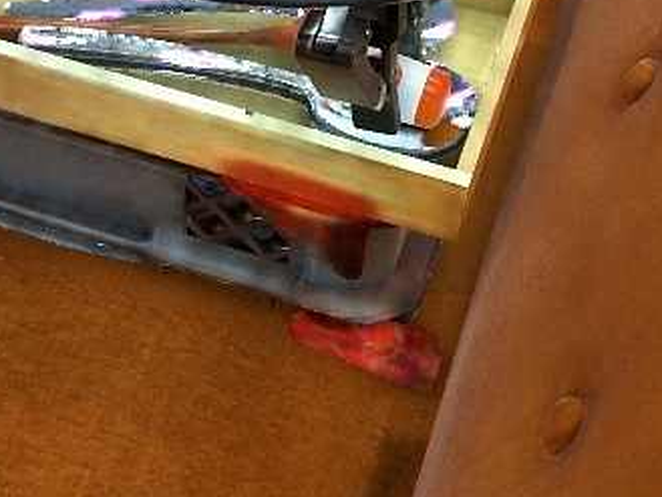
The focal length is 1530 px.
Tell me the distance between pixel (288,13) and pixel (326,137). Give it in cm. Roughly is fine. 11
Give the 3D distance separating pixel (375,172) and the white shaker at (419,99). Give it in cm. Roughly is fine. 4
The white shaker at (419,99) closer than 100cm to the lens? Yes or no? Yes.
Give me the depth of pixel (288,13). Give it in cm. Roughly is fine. 80
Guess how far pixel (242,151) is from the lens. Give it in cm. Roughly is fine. 74
